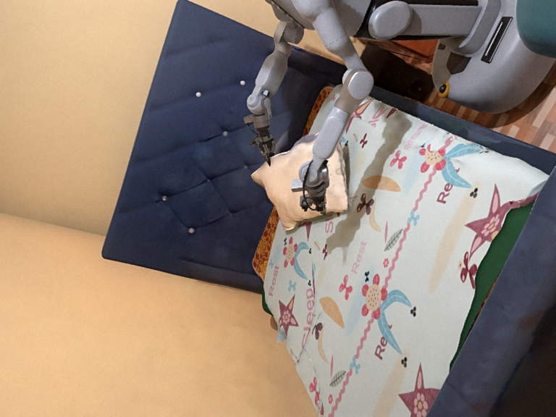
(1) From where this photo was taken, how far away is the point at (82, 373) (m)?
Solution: 2.19 m
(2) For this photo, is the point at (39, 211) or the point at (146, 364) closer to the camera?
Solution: the point at (146, 364)
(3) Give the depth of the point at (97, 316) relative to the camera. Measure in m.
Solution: 2.53 m
